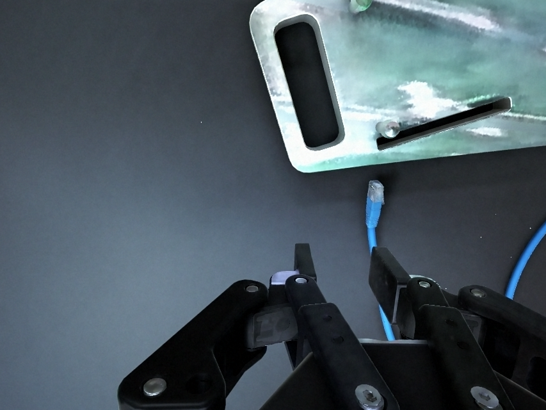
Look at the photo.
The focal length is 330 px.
- Is the blue cable near (511, 282) nearer than 61 cm to the camera or not?
- yes
- Is the spot at pixel (284, 355) nearer than 70 cm to the camera or not?
- yes
- Is the spot at pixel (306, 91) nearer than 10 cm to the camera or not?
- no
- Is the spot at pixel (467, 78) nearer than 50 cm to the camera or not?
- yes
